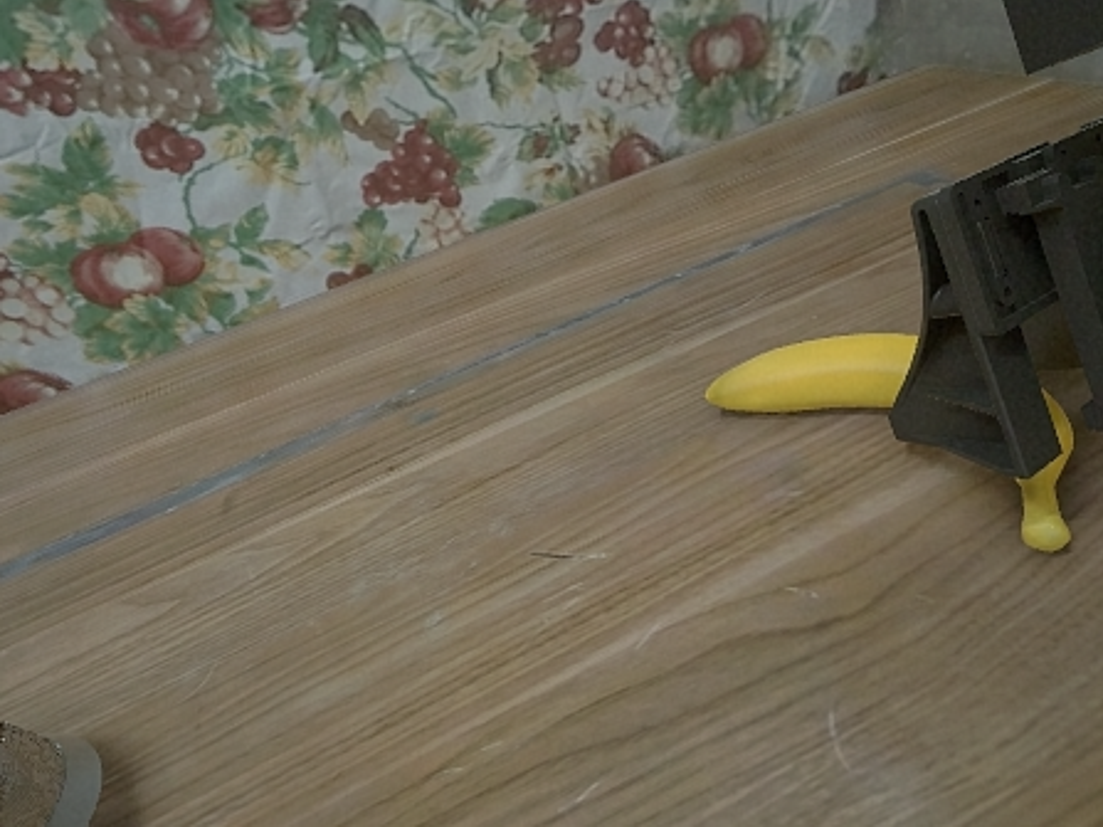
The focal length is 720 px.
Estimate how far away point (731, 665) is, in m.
0.26
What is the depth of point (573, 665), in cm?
28.0
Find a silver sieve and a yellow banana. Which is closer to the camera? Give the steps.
Silver sieve: pixel (62, 751), depth ~ 27.5 cm
Yellow banana: pixel (869, 366), depth ~ 33.9 cm
Compare the depths: 27.5 < 33.9
Answer: silver sieve
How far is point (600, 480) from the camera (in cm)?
36.6
